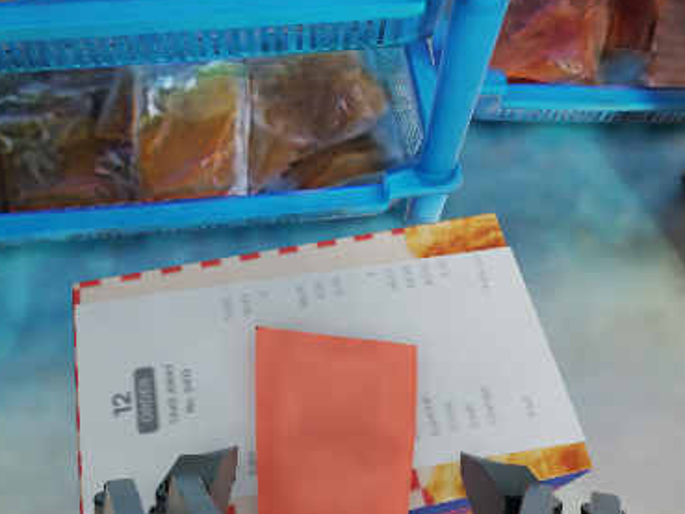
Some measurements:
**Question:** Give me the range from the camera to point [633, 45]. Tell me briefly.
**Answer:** Along the camera's viewing axis, point [633, 45] is 469 millimeters out.

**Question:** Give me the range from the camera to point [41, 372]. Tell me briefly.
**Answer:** Along the camera's viewing axis, point [41, 372] is 361 millimeters out.

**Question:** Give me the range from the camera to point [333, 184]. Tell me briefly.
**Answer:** Along the camera's viewing axis, point [333, 184] is 403 millimeters out.

